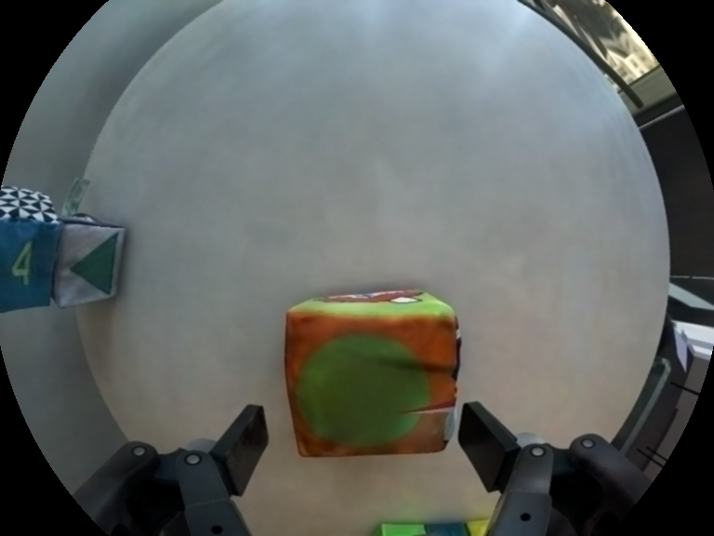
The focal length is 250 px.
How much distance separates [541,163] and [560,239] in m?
0.073

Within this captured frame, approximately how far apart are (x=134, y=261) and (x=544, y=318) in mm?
394

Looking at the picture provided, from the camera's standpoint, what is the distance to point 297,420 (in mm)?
103

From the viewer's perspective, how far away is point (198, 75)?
0.178 meters

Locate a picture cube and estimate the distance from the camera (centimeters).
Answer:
(363, 364), 10.0 centimeters

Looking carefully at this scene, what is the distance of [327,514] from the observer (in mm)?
186

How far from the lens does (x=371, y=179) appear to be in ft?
0.587

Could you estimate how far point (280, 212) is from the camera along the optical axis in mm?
180

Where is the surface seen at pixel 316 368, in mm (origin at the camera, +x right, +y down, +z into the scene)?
(-17, 43, 101)

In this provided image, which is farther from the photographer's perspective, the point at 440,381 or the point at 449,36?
the point at 449,36

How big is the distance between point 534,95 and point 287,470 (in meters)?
0.459

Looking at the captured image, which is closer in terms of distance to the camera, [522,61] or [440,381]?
[440,381]

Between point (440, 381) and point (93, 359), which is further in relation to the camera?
point (93, 359)

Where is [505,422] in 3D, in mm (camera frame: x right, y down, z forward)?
(144, 150, 182)

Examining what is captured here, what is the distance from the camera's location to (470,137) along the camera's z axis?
177 millimetres

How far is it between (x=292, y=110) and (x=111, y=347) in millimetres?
327

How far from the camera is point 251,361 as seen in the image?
182 mm

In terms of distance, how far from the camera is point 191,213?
180mm
